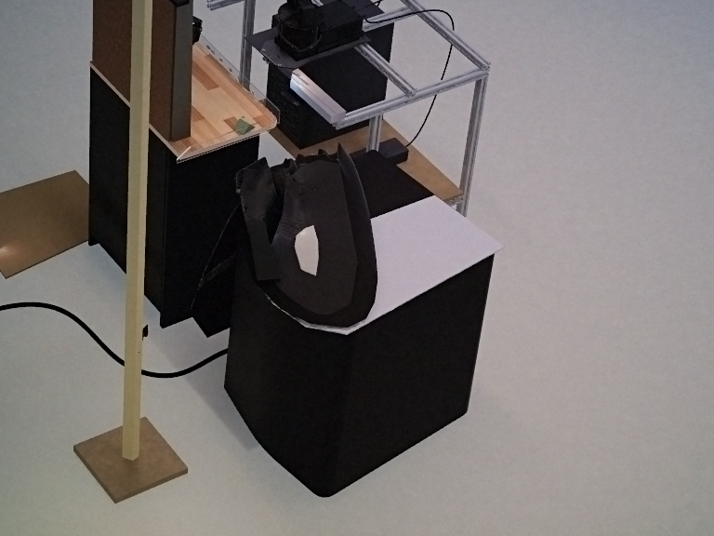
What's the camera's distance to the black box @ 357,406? Somewhere near 4.48 metres.
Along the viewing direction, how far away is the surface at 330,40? I'd say 4.87 metres.
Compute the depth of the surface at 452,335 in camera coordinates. Estimated at 4.60 metres.
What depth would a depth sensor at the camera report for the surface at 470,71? 4.93 metres, roughly.
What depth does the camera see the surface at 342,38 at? It's 4.89 metres away.
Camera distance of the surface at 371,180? Close to 4.66 metres.
